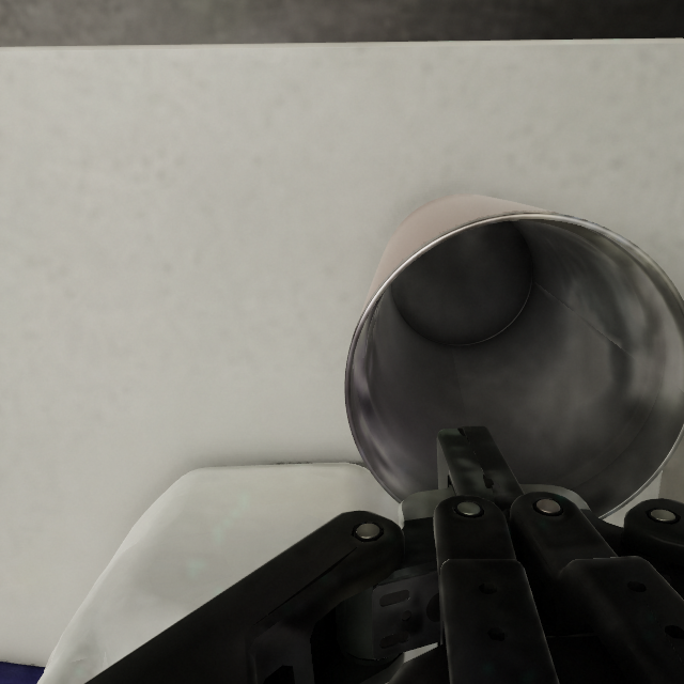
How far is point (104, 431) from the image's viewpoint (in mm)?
348

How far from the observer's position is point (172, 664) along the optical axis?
0.087 meters

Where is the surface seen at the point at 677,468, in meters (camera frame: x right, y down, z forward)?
(0.240, 0.091, 0.498)

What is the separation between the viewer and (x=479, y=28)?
108.1cm

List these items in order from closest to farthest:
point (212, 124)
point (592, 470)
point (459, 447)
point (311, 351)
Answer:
point (459, 447)
point (592, 470)
point (212, 124)
point (311, 351)

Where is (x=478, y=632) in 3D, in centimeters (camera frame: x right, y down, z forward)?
(1.7, 3.5, 8.5)

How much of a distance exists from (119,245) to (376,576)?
0.816 ft

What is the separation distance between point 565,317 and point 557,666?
18.6 centimetres

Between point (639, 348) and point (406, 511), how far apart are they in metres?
0.101

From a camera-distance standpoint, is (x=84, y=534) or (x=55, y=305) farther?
(x=84, y=534)

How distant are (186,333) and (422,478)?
0.165 m

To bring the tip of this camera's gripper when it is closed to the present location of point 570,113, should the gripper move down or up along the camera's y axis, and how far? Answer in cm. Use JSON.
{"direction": "up", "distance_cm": 12.5}

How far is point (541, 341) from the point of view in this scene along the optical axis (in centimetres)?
27.4

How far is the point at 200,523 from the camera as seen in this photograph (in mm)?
288

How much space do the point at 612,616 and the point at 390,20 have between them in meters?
1.133

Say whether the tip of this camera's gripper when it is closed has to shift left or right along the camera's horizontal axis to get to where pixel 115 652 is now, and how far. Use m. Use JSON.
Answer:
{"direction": "left", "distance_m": 0.106}

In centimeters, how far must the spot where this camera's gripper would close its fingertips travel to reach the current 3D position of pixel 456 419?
7.8

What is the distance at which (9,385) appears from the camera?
1.129ft

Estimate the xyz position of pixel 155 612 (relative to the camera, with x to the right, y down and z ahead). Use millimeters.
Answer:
(-63, 92, 237)

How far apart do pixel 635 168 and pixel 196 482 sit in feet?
0.780

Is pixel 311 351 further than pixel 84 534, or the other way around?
pixel 84 534

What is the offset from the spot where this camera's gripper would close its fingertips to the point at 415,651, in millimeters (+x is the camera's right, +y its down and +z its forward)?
(-4, 78, 73)

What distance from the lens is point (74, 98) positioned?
0.989ft

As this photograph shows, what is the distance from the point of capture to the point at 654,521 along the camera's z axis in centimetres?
11.6

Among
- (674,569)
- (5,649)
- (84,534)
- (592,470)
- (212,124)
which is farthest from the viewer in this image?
(5,649)

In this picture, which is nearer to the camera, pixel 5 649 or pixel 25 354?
pixel 25 354

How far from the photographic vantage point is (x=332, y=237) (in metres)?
0.312
